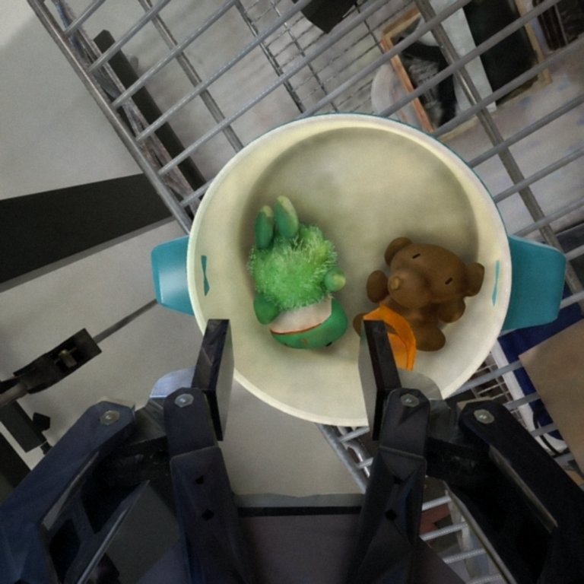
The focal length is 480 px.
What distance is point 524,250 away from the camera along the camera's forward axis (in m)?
0.17

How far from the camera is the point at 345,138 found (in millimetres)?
222

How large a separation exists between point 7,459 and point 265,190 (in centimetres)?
23.5

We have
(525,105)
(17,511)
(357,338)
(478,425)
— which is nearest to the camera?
(17,511)

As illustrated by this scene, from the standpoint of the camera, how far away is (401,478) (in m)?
0.10

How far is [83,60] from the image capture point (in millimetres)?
244

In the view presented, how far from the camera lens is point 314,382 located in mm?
230

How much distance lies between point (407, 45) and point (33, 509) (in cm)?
21.4

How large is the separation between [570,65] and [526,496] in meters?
0.60

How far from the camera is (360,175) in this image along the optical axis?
0.741ft

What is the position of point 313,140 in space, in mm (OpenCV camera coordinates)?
(10, -71, 224)

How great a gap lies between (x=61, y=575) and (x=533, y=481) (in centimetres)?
10.9

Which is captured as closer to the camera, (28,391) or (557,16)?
(28,391)

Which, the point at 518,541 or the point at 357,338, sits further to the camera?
the point at 357,338

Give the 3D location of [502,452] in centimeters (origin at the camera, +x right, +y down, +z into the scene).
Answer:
(5.0, 3.8, 11.5)

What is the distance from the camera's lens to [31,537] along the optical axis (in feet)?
0.32

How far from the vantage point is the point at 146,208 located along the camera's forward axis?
2.379 feet
